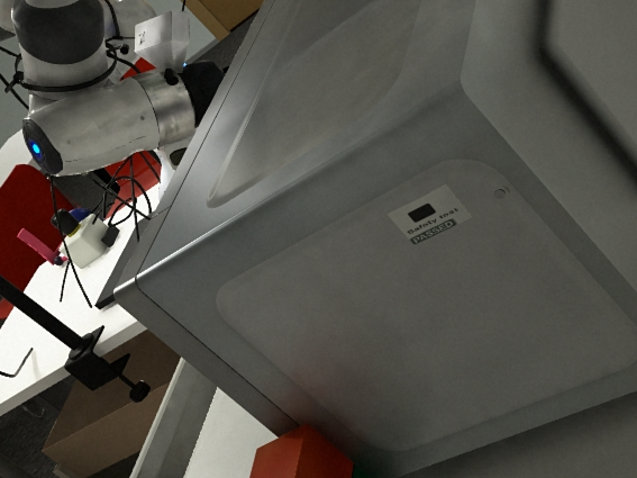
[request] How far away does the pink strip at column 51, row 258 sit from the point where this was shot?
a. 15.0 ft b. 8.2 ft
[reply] b
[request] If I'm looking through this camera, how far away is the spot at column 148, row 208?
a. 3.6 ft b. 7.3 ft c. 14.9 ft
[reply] b
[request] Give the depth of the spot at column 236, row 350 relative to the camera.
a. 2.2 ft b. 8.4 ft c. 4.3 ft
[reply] a
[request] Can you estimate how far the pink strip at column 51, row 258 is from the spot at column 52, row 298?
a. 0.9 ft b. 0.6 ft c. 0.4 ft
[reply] b
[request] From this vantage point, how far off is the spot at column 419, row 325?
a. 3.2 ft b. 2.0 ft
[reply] b
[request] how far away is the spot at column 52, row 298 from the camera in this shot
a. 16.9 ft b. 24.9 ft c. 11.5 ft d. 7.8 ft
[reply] d
